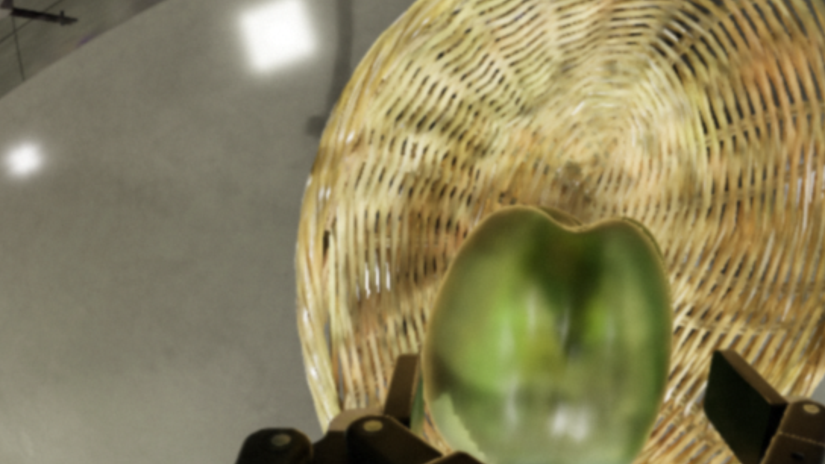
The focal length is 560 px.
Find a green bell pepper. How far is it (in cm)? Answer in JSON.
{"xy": [561, 378], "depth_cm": 14.3}
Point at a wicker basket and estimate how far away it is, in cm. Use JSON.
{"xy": [542, 143], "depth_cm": 19.4}
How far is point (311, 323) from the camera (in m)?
0.152
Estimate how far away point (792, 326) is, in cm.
16.8
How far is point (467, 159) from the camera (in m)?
0.185
